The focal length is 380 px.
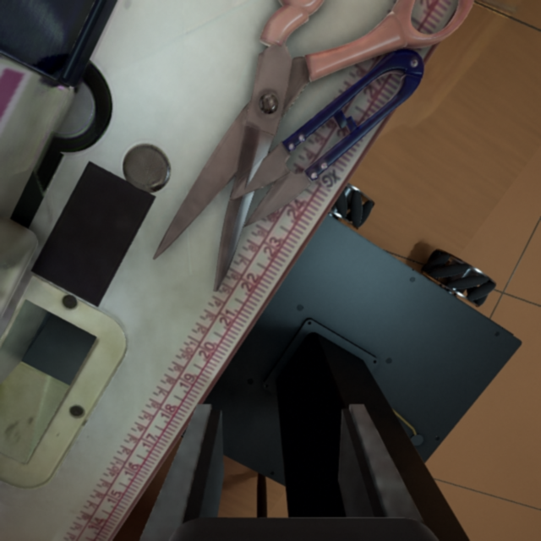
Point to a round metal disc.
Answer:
(143, 172)

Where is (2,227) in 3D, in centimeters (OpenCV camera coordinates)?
(-13.7, -2.2, 19.7)

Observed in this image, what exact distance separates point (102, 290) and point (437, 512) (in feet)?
1.319

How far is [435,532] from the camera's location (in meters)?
0.363

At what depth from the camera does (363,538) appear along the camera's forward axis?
0.031 meters

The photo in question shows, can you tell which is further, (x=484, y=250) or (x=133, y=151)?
(x=484, y=250)

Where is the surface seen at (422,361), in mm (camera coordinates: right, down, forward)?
(313, 188, 793)

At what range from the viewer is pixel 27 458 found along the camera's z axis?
253 mm

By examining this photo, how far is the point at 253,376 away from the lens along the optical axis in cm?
78.8

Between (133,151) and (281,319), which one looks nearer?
(133,151)

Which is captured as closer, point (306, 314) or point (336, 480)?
point (336, 480)

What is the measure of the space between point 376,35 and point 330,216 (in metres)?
0.557

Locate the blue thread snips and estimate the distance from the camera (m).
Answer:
(414, 73), 0.197 m

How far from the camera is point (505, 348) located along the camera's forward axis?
31.21 inches

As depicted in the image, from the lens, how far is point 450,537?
0.372m

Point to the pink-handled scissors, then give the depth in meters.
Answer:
(279, 83), 0.196 meters

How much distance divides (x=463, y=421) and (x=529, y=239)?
0.550 metres

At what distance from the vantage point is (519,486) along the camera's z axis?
1.189 meters

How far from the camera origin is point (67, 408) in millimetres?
242

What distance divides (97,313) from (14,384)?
0.104 m
